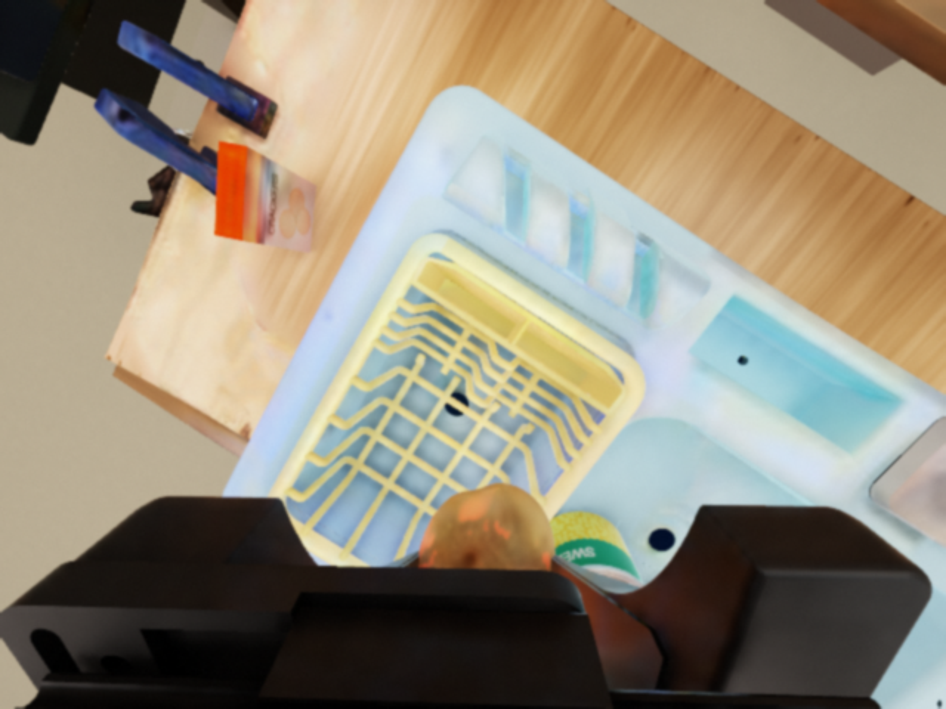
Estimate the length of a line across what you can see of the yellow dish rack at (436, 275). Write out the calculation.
True span ≈ 12.8 cm
Edge pixels: (340, 368), (558, 510)
Span in the image = √((558 - 340)² + (510 - 368)²) = 260 px
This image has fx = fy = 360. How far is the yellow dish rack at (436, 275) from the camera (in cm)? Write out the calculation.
Depth = focal length · true span / span in the image = 360 · 12.8 / 260 = 17.7 cm
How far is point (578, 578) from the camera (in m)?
0.100
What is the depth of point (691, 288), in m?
0.142
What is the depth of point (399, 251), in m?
0.167
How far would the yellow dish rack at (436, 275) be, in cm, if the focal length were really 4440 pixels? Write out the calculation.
Depth = focal length · true span / span in the image = 4440 · 12.8 / 260 = 218.6 cm
